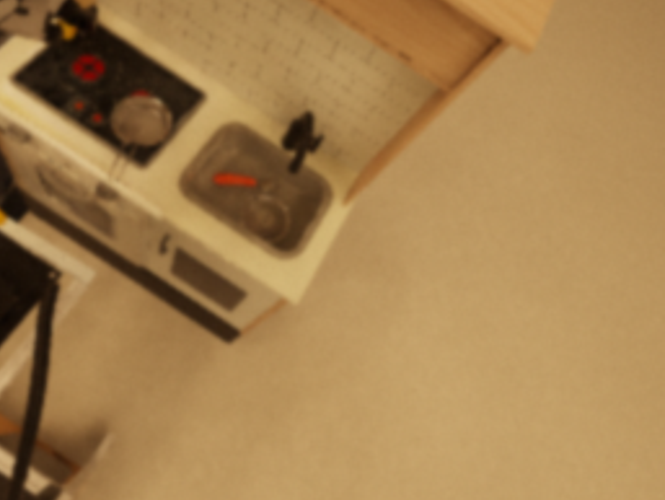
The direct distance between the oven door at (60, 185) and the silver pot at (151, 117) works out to 0.23 m.
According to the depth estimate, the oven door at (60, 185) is 0.91 m from the camera.
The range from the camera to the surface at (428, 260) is 1.77 m.
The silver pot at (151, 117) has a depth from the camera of 0.85 m.
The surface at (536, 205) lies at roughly 2.00 m from the camera.
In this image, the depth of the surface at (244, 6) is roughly 0.73 m.
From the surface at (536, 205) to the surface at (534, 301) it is 0.38 m.
